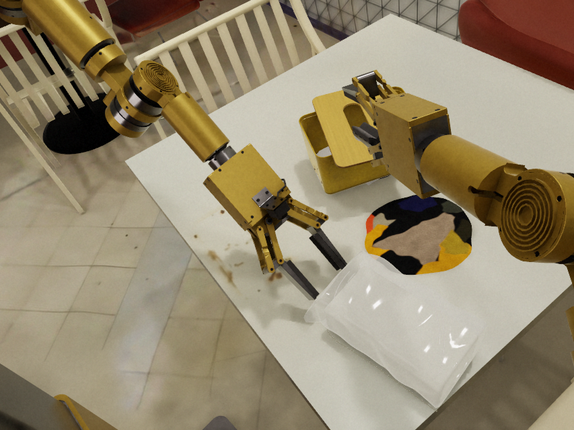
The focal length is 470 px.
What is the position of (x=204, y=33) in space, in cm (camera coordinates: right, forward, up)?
(-22.3, 130.5, 49.6)

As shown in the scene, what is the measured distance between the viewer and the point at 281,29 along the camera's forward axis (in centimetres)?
140.0

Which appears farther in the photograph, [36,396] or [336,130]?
[336,130]

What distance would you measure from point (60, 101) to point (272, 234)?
1.49 m

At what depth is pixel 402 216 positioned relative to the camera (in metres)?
0.81

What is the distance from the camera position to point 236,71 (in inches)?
54.54

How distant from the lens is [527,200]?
31.1cm

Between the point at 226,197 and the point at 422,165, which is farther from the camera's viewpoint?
the point at 226,197

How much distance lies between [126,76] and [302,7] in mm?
861

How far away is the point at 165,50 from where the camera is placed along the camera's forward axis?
1272 millimetres

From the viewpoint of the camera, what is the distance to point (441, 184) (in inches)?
15.37

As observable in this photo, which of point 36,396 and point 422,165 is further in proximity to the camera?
point 36,396

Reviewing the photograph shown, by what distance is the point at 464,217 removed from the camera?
2.572ft

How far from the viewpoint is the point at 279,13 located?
1379mm

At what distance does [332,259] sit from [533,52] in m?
0.71

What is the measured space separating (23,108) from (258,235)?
147.9 cm

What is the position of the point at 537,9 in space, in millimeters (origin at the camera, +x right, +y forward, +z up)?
(510, 946, 419)

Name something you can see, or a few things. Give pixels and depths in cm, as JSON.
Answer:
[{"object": "plastic wrapper", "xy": [412, 332], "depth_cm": 58.2}, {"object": "slatted chair", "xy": [68, 72], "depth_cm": 206.6}]
